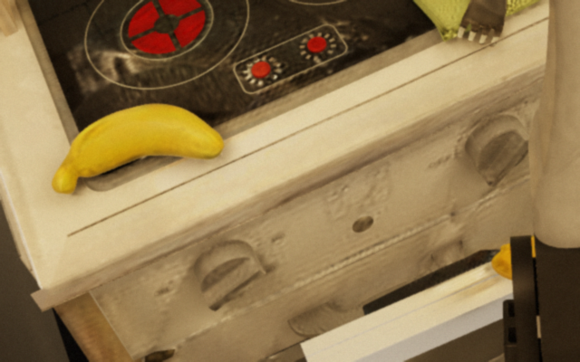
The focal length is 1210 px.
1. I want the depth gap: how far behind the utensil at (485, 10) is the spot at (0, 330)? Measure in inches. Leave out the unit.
16.0
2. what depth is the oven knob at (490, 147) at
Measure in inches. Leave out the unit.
28.5
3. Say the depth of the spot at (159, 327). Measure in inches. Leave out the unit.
29.7
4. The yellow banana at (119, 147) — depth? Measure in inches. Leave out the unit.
27.1
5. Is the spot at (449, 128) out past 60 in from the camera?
Nope
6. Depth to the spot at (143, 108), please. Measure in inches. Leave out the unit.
27.2
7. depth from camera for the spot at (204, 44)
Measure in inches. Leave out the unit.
29.5
